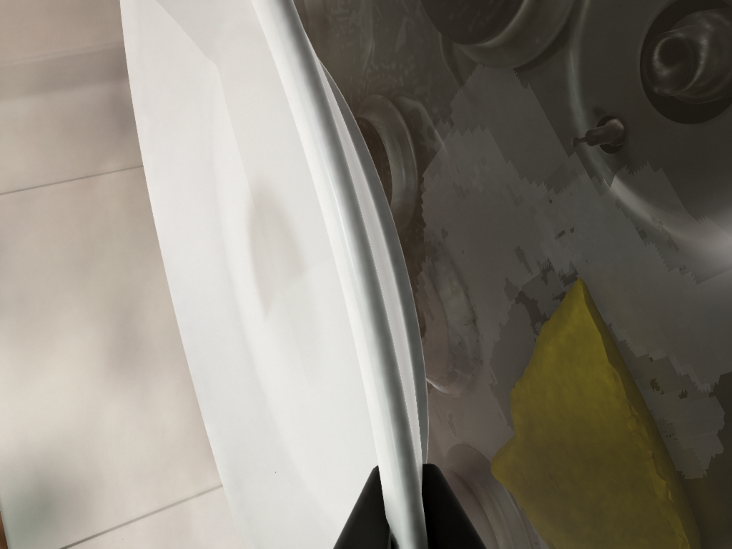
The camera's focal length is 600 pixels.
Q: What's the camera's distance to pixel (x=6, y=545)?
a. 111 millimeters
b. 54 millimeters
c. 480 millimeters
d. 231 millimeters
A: c
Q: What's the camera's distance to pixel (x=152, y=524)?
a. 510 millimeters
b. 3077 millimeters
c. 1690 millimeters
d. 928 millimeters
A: a
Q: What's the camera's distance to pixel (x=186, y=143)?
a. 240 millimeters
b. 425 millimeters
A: a
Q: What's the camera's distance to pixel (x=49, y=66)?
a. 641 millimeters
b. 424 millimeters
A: a
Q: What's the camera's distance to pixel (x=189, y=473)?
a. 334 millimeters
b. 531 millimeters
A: b
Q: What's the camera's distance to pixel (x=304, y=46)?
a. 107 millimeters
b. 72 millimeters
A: b
